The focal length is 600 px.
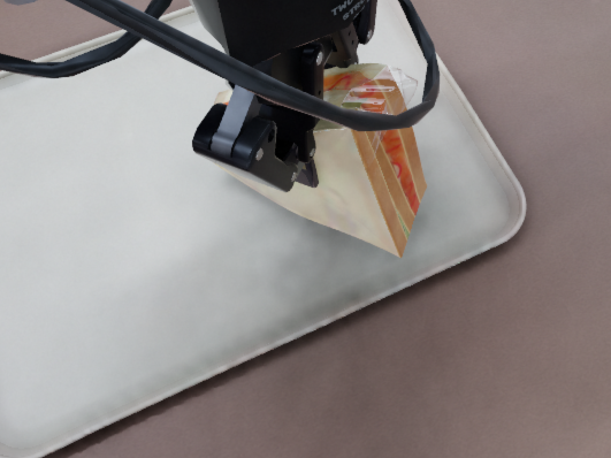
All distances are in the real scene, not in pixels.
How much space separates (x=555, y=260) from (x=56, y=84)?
37.9 centimetres

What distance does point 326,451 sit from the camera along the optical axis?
0.362 m

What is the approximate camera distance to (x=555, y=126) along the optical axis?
43.9cm

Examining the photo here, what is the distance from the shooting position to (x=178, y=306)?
39.0cm

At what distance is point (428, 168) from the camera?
1.390 ft

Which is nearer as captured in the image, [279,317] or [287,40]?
[287,40]

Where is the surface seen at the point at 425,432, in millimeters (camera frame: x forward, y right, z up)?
(366, 74, -125)

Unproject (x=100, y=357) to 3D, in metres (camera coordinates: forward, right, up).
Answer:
(0.379, -0.127, -0.080)

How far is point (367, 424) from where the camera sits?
0.368 m

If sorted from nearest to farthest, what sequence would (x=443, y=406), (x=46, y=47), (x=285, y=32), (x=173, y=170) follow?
(x=285, y=32), (x=443, y=406), (x=173, y=170), (x=46, y=47)

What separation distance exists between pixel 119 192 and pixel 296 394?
18.3cm

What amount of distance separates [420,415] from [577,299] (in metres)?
0.133

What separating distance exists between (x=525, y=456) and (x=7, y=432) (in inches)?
12.28

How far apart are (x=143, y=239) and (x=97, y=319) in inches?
2.31

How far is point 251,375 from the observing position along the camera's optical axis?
0.378 meters

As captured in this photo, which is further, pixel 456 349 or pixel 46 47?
pixel 46 47

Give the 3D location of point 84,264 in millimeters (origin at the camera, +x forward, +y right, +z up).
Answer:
(401, -145, -23)

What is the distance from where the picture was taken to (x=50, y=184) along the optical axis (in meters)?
0.420

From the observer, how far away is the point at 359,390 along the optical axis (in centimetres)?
37.5

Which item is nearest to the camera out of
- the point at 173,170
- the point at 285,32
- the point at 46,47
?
the point at 285,32

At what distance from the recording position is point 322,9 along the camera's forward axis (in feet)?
0.672

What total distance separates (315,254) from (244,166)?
0.577ft
